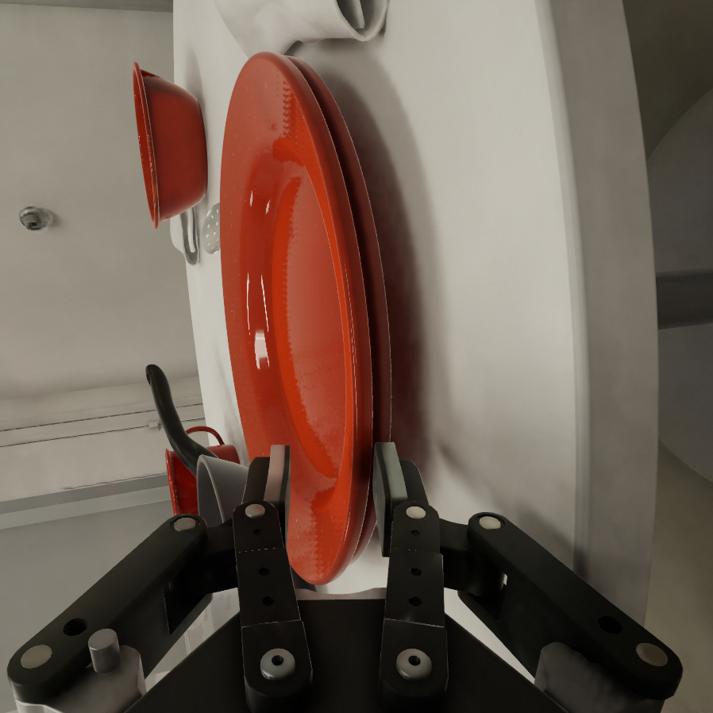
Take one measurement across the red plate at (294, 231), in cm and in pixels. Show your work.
True size: about 22.7 cm
Edges: (266, 51), (326, 584)
Size in pixels = sqrt((326 - 266)^2 + (584 - 51)^2) = 536 px
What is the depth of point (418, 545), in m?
0.15
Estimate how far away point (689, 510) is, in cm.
97.1
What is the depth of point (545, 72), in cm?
14.0
